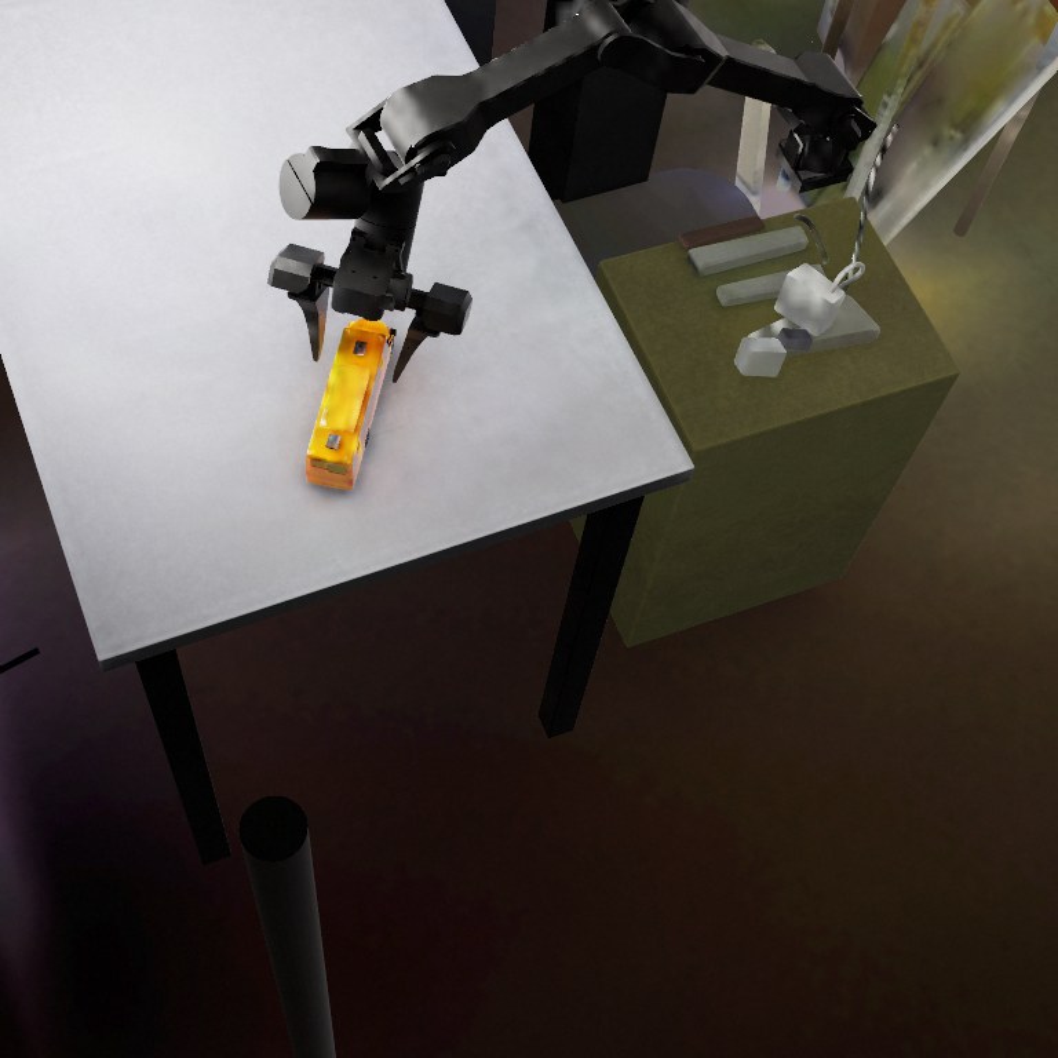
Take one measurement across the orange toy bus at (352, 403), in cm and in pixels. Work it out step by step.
True span: about 5.3 cm
Edge pixels: (323, 395), (374, 410)
Span in the image = sqrt((374 - 323)^2 + (410 - 395)^2) = 53 px
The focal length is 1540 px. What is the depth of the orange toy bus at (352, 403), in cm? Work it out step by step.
Distance = focal length * true span / span in the image = 1540 * 5.3 / 53 = 154.0 cm
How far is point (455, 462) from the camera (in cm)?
150.1
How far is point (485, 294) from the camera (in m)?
1.603
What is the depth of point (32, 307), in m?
1.545
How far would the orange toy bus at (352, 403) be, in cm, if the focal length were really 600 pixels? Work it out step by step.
Distance = focal length * true span / span in the image = 600 * 5.3 / 53 = 60.0 cm
